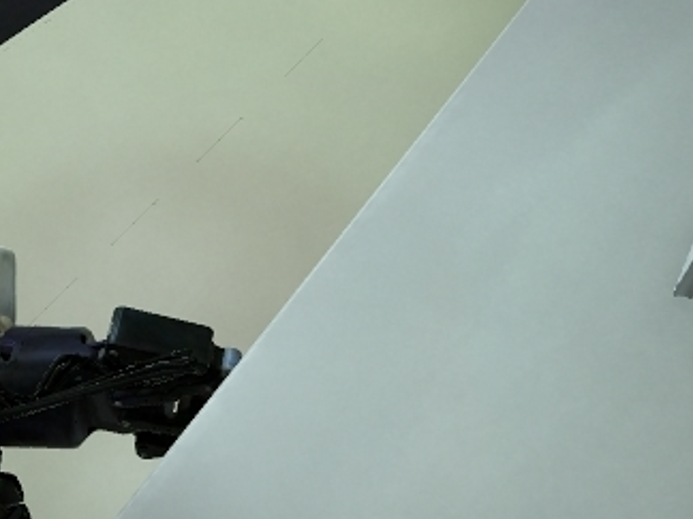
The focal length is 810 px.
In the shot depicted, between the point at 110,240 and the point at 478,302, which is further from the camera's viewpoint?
the point at 110,240

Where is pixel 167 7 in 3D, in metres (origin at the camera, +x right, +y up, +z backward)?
(-0.456, 0.644, -2.033)

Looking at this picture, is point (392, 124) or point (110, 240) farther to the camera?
point (392, 124)

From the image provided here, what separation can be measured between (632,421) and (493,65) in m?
0.273

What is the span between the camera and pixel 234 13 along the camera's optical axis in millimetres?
2029

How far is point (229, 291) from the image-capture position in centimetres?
147.6

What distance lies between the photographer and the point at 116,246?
1529 millimetres

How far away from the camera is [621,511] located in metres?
0.359

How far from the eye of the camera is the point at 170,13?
6.613ft

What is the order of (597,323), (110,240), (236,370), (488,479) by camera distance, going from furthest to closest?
(110,240) > (597,323) > (236,370) > (488,479)

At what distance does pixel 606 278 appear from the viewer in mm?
441

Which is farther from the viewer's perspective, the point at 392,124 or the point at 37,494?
the point at 392,124

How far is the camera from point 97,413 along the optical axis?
0.506 m

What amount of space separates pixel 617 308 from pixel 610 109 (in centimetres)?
16.5

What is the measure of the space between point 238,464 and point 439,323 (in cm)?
12.5

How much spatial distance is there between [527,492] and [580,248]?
0.151m

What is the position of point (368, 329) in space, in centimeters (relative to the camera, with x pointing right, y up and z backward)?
(1.1, -3.6, -41.2)

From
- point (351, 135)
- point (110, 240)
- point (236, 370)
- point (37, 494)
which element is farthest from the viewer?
point (351, 135)

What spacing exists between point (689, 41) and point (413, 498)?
1.348 feet

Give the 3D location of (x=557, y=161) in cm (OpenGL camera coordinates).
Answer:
(12.9, 6.1, -49.8)

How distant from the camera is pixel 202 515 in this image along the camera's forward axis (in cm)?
34.7

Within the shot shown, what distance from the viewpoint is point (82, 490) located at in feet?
4.023

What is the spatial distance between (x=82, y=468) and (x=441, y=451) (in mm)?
1012
